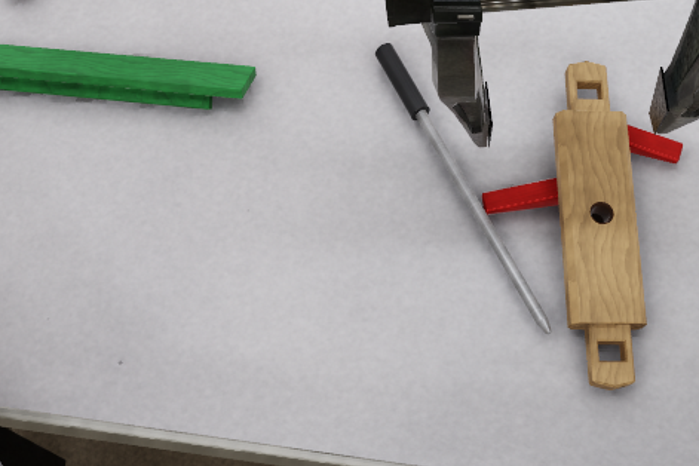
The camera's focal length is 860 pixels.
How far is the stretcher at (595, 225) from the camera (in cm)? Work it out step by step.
Actual span ≈ 3.6 cm
Edges: (561, 228), (636, 222)
Span in pixels = sqrt((636 - 561)^2 + (228 - 222)^2) = 75 px
Distance from the camera = focal length * actual span / span in pixels = 860 * 3.6 / 75 = 41.3 cm
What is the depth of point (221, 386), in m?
0.416
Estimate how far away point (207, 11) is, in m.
0.499
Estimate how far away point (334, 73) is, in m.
0.477
